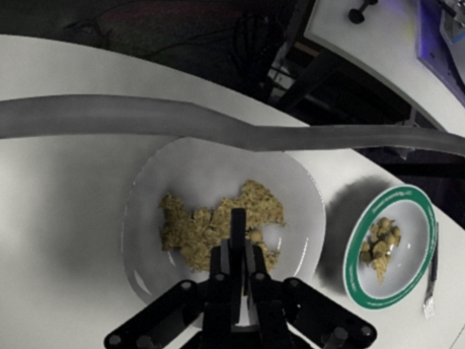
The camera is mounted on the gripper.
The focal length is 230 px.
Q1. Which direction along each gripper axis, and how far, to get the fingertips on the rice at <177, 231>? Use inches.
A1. left 2.3in; down 1.4in; forward 3.1in

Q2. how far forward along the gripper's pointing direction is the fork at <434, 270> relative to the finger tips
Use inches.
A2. 2.2in

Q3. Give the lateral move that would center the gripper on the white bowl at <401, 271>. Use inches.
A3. right 9.5in

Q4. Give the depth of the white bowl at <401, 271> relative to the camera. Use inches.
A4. 9.6in

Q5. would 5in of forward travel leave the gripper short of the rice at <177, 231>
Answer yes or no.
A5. no

